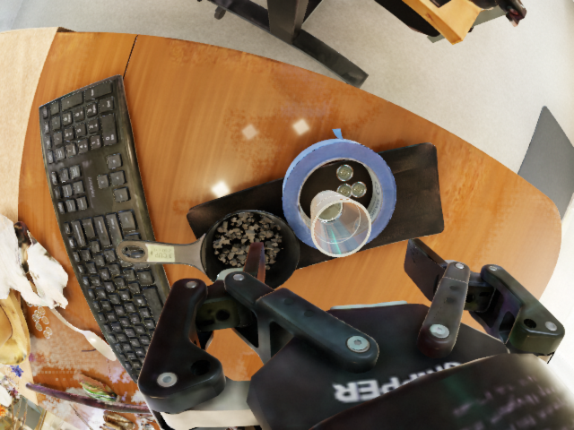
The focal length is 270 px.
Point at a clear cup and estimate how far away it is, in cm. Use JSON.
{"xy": [333, 215], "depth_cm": 27.5}
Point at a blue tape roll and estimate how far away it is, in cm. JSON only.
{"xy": [307, 166], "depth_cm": 23.0}
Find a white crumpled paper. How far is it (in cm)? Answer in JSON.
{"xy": [43, 277], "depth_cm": 27.6}
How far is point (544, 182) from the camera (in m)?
1.074
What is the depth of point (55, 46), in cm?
21.3
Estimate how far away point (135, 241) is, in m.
0.215
